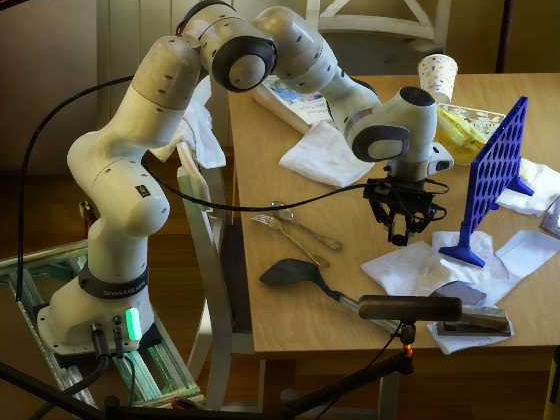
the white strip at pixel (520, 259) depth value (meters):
4.3
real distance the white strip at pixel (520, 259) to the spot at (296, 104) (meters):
0.6
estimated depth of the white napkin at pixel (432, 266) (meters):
4.2
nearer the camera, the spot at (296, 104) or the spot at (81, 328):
spot at (81, 328)
